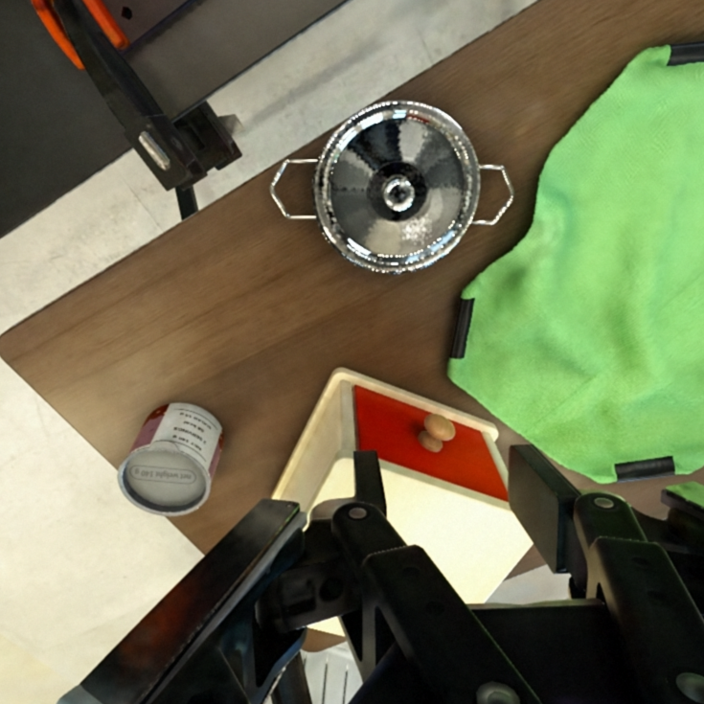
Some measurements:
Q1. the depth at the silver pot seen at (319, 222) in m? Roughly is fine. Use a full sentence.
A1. The depth at the silver pot seen at (319, 222) is 0.31 meters.

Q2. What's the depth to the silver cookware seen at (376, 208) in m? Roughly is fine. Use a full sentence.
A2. The depth of the silver cookware seen at (376, 208) is 0.31 meters.

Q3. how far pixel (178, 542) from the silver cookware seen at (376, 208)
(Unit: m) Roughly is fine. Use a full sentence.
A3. A straight line from pixel (178, 542) to the silver cookware seen at (376, 208) would be 1.40 meters long.

